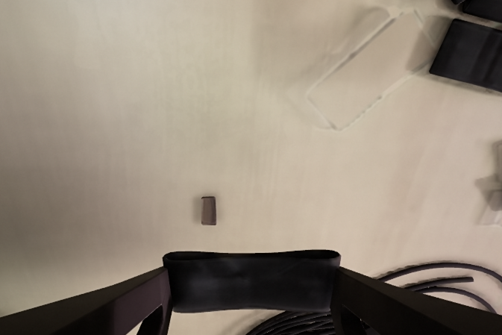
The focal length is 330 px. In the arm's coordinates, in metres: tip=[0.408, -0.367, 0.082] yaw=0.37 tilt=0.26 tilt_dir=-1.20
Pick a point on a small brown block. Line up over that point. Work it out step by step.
Small brown block: pixel (209, 218)
Where the gripper would land: (249, 173)
Gap right in the picture ≈ -0.024 m
Gap up in the picture ≈ -0.029 m
Picture right, in the arm's axes = (cos(yaw), sin(yaw)) = (cos(0.37), sin(0.37)) = (0.932, 0.362)
Picture up, in the arm's axes = (-sin(yaw), cos(yaw)) = (-0.362, 0.932)
Move = gap right × picture right + gap up × picture up = -0.024 × (0.932, 0.362) + (-0.029) × (-0.362, 0.932) = (-0.012, -0.036) m
Goal = tip + move = (0.408, -0.367) + (-0.012, -0.036) = (0.396, -0.403) m
Distance to move = √((-0.012)² + (-0.036)²) = 0.038 m
Lined up before the move (within 0.02 m)? 0.038 ≥ 0.02, so no
